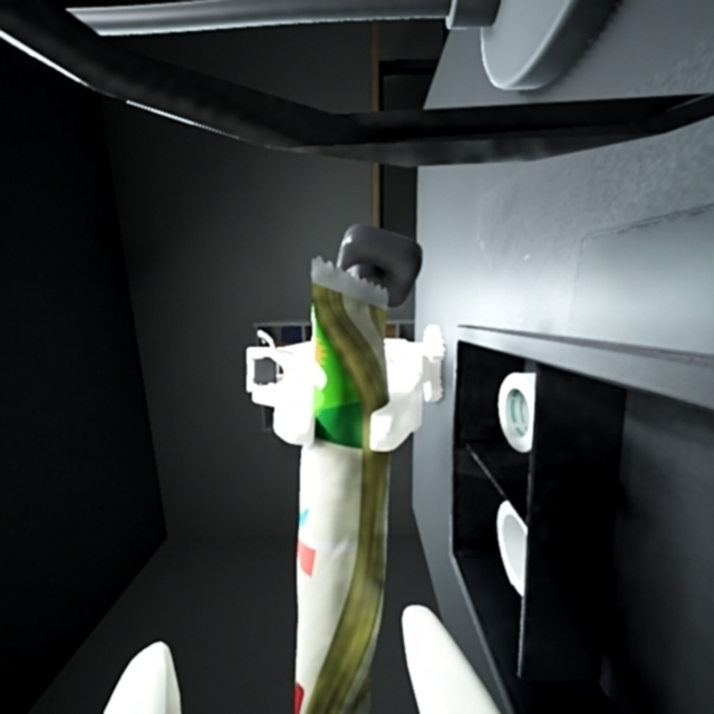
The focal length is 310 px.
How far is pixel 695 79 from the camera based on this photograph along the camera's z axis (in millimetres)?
100

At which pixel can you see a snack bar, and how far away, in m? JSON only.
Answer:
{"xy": [329, 686], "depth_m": 0.087}

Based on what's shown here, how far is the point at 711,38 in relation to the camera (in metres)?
0.096

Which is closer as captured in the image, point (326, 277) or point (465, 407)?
point (326, 277)

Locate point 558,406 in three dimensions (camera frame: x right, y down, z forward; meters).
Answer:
(0.082, 0.020, 0.125)

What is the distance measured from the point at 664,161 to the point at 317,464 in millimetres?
160

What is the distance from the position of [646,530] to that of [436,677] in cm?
10.2

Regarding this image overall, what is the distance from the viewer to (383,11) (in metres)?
0.192

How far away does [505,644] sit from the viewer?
0.160 meters

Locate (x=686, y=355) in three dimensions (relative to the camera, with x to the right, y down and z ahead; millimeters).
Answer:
(65, 0, 61)

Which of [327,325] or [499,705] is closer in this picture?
[327,325]

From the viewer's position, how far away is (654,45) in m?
0.114

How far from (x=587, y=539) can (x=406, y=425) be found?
10.0 cm

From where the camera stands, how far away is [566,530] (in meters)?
0.132

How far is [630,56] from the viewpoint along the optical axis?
0.406 feet

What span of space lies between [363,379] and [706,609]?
0.130m

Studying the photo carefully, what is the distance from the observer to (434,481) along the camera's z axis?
0.471m

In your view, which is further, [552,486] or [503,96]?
[503,96]
